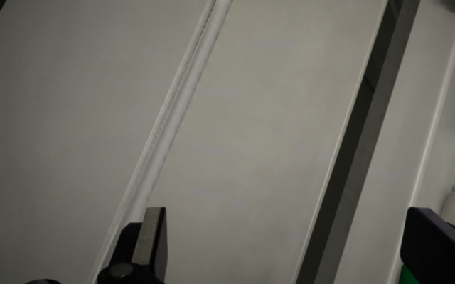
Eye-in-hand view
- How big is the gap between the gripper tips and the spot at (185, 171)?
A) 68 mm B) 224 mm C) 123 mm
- B
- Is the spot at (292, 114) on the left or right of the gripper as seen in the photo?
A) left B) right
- B
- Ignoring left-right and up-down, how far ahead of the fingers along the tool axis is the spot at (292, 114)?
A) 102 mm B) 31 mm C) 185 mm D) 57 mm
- C
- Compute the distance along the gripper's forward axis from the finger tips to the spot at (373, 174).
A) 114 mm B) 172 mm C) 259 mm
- A
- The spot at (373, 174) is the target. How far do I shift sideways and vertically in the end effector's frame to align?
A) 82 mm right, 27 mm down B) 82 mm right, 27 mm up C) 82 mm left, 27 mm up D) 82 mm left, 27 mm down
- A
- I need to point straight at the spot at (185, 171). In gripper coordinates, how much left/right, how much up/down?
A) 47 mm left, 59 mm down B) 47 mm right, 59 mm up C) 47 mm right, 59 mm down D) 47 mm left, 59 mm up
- A
